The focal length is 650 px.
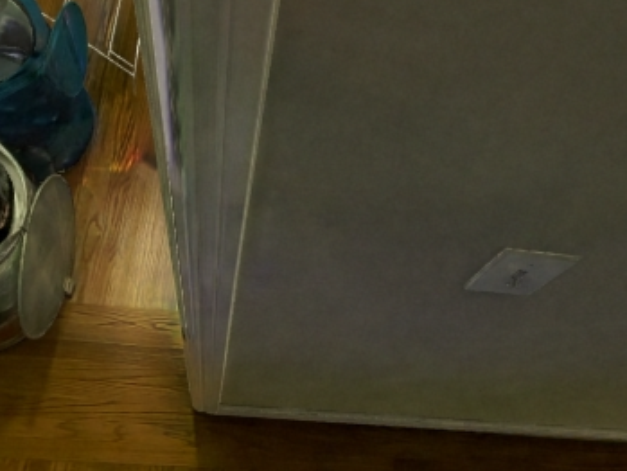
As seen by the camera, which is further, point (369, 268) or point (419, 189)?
point (369, 268)

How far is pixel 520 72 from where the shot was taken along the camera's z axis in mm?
372

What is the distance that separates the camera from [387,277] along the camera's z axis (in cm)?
72.9

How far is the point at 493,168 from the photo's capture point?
1.578 ft

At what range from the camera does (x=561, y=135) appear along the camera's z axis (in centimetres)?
43.2

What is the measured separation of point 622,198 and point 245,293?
466 mm

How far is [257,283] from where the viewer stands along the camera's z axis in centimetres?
77.5

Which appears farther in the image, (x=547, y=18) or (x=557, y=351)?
(x=557, y=351)

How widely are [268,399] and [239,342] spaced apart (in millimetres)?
614

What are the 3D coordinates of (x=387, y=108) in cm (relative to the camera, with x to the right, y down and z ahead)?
(4.9, -8.3, 41.7)

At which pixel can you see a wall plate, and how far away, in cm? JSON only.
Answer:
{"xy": [539, 265], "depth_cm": 65.2}

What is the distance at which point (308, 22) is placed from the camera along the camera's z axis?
346mm

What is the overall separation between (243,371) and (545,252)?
2.634 feet

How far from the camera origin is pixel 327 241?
0.64 m

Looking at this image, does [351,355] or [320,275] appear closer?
[320,275]

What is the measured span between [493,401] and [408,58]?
4.238 ft

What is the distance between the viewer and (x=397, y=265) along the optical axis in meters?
0.69

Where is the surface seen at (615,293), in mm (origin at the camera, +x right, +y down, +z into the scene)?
(350, 68, 732)
